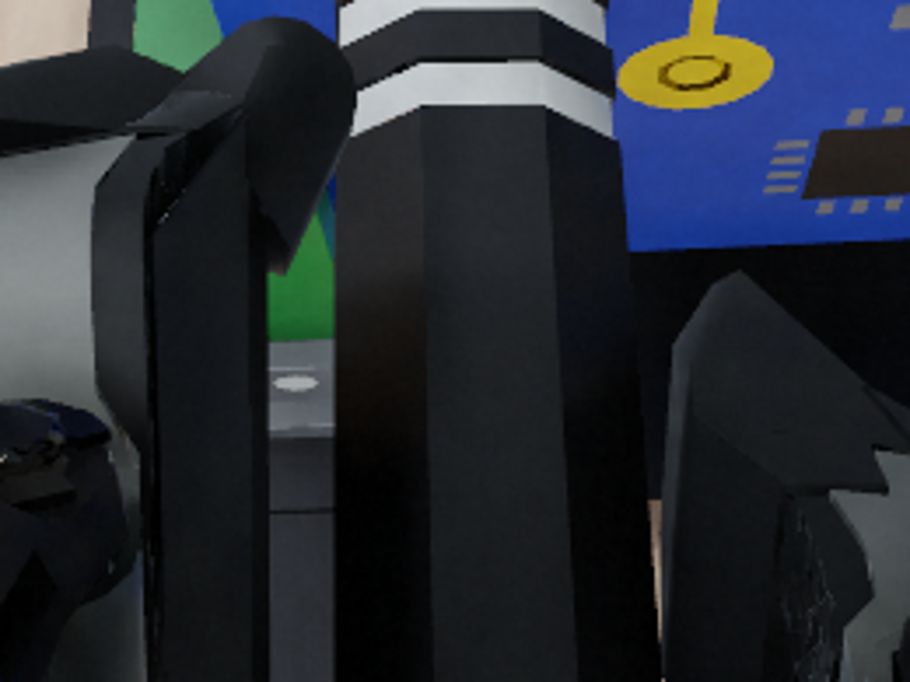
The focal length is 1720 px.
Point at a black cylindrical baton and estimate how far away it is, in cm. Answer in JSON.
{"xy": [505, 50], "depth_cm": 12.9}
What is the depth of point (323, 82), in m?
0.103
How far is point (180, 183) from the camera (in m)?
0.094
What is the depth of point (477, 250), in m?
0.122
